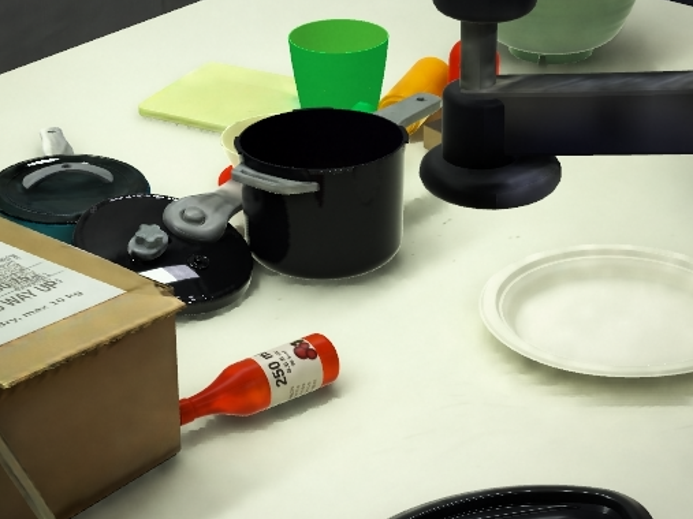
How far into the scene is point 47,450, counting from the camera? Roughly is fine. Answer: 108cm.
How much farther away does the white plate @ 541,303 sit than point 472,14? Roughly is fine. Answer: 63cm.
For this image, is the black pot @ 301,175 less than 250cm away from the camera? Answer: Yep.
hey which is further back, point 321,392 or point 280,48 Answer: Point 280,48.
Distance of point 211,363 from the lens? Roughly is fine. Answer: 127cm.
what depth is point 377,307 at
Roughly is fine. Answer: 134cm.
